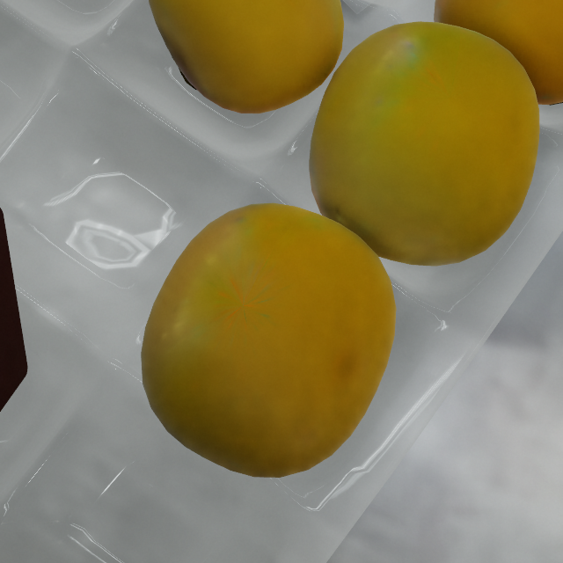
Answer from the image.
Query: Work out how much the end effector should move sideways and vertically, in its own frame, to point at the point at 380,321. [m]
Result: The gripper should go 0.016 meters to the right and 0.024 meters down.
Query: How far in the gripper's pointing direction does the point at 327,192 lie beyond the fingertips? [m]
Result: 0.062 meters or so.
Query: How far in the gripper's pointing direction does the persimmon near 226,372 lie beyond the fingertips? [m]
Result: 0.029 meters or so.
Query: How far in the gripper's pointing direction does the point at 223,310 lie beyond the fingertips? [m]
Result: 0.035 meters or so.
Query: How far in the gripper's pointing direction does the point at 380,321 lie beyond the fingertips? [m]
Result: 0.042 meters or so.
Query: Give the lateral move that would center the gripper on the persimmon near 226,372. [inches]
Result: That's 0.5 inches to the left.
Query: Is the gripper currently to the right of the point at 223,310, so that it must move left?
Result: Yep.
